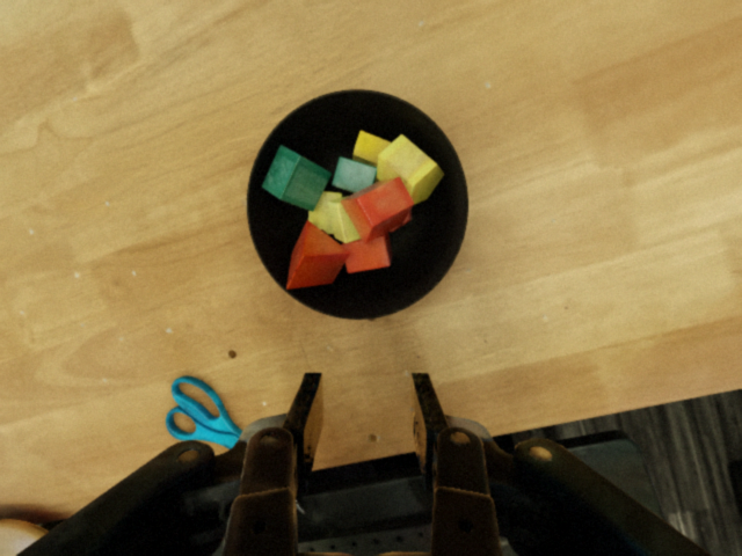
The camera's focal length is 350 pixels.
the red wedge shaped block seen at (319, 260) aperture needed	1.7 inches
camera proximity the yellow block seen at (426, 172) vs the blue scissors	the yellow block
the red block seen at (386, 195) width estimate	1.9 inches
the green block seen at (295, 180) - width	1.8 inches
